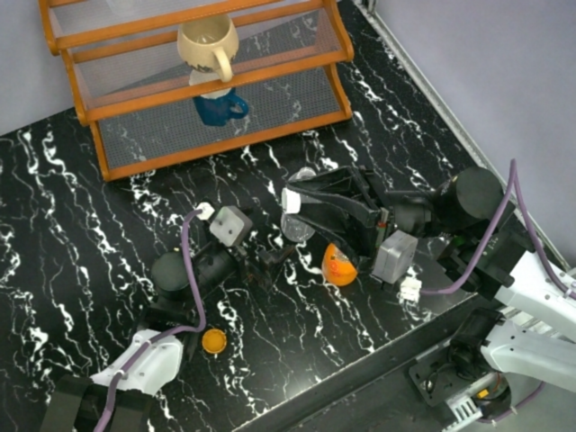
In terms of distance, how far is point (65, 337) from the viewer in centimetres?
100.9

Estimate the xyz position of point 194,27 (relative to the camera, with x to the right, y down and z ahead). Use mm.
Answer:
(-165, -334, 1050)

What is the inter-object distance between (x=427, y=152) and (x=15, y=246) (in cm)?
80.1

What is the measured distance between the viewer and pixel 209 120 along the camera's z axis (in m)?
1.137

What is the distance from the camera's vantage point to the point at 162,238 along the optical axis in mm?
1090

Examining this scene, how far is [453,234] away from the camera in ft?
2.309

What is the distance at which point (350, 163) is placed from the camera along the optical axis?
45.98 inches

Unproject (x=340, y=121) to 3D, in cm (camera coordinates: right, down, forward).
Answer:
(10.7, -19.1, 120.6)

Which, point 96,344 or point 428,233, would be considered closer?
point 428,233

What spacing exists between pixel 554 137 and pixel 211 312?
67.0cm

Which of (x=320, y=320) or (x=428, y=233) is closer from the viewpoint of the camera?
(x=428, y=233)

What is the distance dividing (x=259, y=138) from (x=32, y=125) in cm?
45.2

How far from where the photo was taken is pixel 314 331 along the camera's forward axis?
102.9 cm

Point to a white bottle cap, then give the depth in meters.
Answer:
[291, 201], 0.685 meters

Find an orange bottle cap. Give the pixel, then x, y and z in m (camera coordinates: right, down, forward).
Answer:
[212,341], at (-0.129, 0.215, 1.014)

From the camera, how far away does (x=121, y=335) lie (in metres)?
1.015

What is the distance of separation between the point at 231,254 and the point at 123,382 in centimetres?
26.8

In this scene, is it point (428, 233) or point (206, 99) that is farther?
point (206, 99)

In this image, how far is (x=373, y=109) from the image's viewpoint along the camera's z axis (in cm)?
122.2
